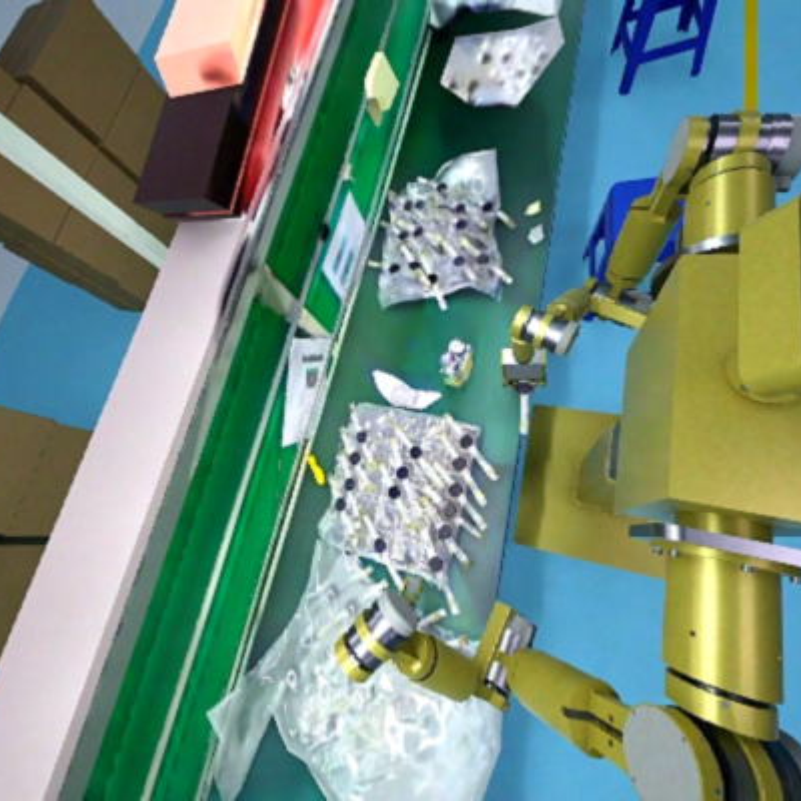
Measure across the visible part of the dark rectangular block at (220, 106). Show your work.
Physical span: about 15.3 cm
Opposite edges: (182, 94), (254, 117)
Apparent span = sqrt((254 - 182)^2 + (117 - 94)^2) = 76 px
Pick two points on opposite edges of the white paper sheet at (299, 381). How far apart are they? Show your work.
Physical span: about 30.1 cm
Opposite edges: (284, 446), (310, 340)
Apparent span = sqrt((310 - 284)^2 + (446 - 340)^2) = 109 px
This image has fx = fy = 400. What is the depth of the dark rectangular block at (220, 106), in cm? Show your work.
Distance = focal length * physical span / apparent span = 400 * 15.3 / 76 = 80.5 cm
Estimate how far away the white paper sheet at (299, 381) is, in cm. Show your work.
Distance = focal length * physical span / apparent span = 400 * 30.1 / 109 = 110.5 cm
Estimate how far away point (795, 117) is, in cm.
55.7
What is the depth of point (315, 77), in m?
0.955
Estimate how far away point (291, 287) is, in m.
1.040
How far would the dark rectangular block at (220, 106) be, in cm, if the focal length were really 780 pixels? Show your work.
Distance = focal length * physical span / apparent span = 780 * 15.3 / 76 = 157.0 cm
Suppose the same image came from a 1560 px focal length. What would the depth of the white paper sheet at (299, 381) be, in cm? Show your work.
Distance = focal length * physical span / apparent span = 1560 * 30.1 / 109 = 430.8 cm
